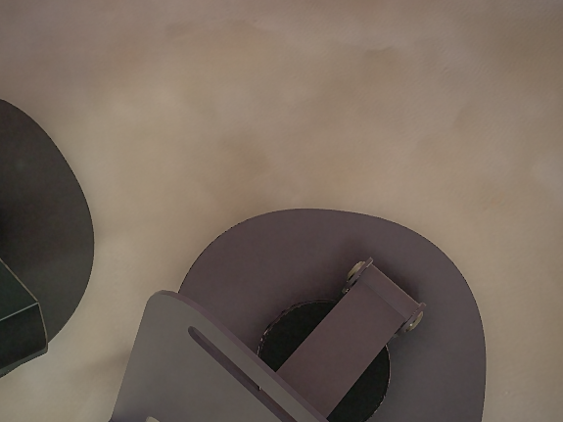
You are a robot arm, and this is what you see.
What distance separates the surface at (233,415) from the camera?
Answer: 0.135 m
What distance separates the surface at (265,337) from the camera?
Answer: 0.206 m
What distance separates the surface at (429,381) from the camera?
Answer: 0.210 m
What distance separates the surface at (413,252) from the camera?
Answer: 0.217 m
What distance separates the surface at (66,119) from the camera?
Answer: 0.228 m
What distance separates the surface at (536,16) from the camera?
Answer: 0.231 m
